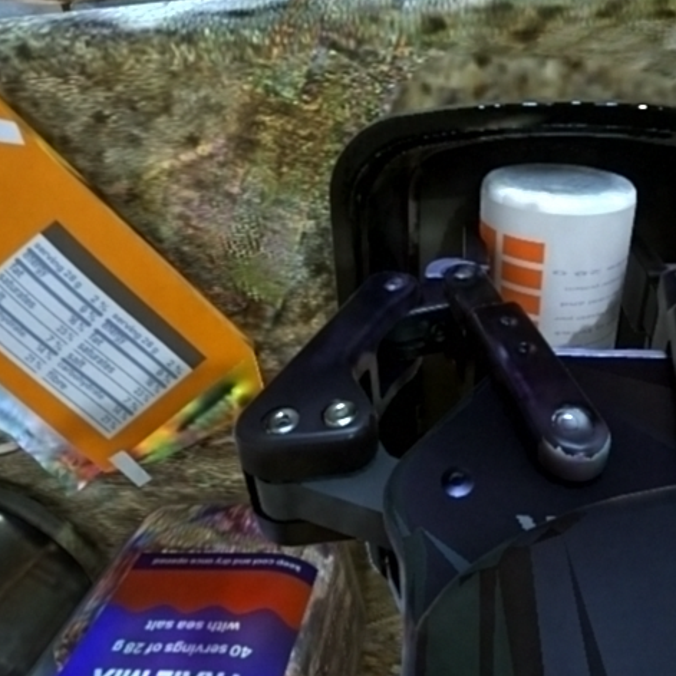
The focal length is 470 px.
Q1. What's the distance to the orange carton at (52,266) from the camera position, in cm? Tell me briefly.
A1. About 21 cm.

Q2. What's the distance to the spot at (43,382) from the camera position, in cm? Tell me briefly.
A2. About 22 cm.

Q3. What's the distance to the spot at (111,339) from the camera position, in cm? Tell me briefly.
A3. About 22 cm.

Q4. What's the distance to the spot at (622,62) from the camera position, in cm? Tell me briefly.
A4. About 12 cm.

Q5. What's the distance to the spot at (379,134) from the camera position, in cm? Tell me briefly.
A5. About 13 cm.

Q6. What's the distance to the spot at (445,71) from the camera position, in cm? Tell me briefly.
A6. About 15 cm.

